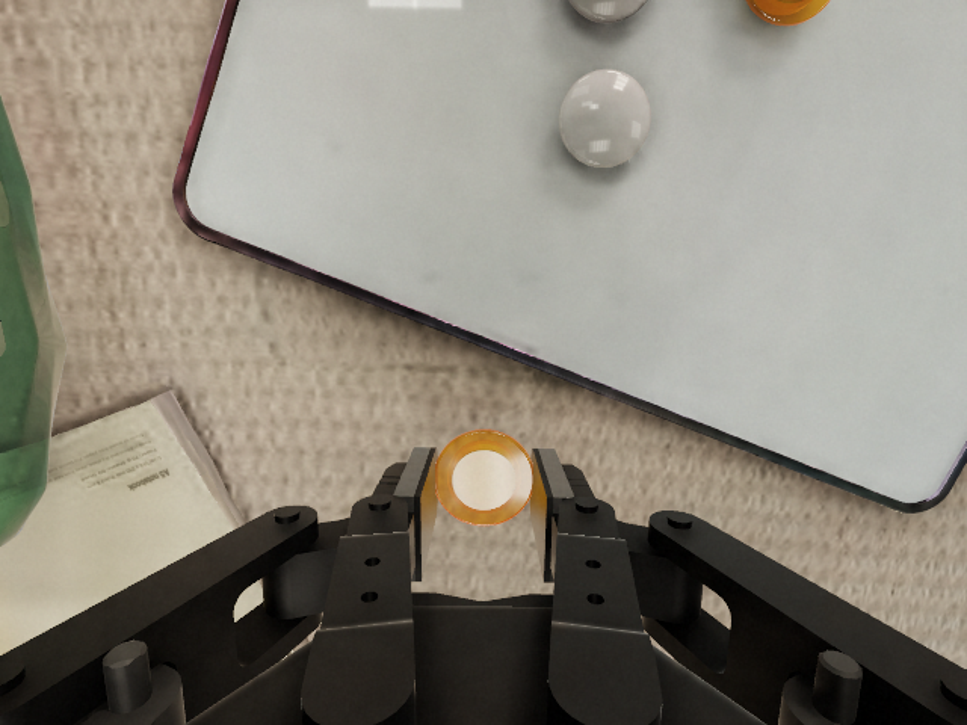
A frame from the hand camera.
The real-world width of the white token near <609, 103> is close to 3 cm.
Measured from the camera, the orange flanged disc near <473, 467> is 15 cm away.
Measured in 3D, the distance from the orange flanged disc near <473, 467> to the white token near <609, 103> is 12 cm.
